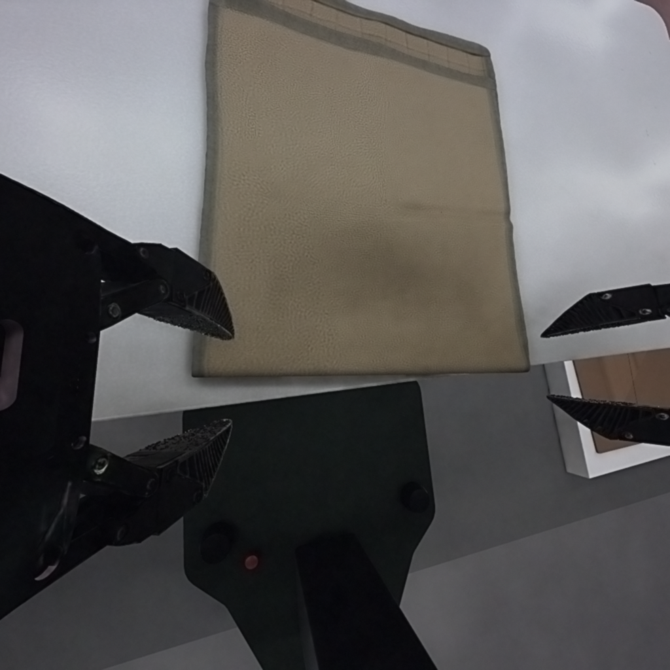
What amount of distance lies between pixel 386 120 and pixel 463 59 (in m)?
0.163

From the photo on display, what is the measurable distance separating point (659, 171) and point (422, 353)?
531 millimetres

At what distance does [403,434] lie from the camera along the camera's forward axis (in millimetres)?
752

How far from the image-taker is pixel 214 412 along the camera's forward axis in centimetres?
64.1

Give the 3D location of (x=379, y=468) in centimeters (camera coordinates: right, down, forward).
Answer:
(11.3, 34.2, 72.2)

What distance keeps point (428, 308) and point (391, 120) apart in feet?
0.687

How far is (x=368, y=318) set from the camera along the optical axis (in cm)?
26.4

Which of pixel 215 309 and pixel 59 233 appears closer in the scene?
pixel 59 233

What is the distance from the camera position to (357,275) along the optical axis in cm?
26.7

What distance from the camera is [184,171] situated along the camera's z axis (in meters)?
0.247

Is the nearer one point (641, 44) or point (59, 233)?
point (59, 233)

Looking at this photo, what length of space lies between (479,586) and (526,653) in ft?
1.057

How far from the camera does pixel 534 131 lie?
375mm

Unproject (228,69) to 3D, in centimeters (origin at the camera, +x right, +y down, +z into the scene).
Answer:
(-10.0, -24.7, 26.2)

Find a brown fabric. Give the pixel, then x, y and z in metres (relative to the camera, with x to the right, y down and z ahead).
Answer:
(329, 225), at (-0.005, -0.104, 0.266)

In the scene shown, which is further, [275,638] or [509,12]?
[275,638]

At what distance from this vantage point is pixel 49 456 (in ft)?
0.190

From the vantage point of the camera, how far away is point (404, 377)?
0.275m
